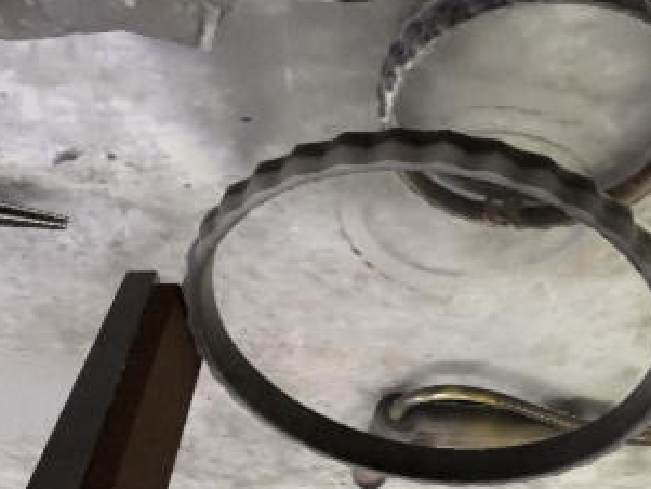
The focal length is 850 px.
sensor-to-dark grey bangle seen at <327, 156> distance ... 3 inches.
camera range to the spot at <174, 22> ... 5 inches.
larger camera distance the spot at <433, 150> or the spot at <394, 472> ... The spot at <394, 472>.
distance between the dark grey bangle seen at <327, 156> and the spot at <174, 22> ... 2 inches.
the spot at <383, 455> distance from viewpoint ... 5 inches.
the spot at <433, 150> distance from the spot at <394, 472> ... 2 inches.
estimated depth of the spot at <228, 219> ... 4 inches.
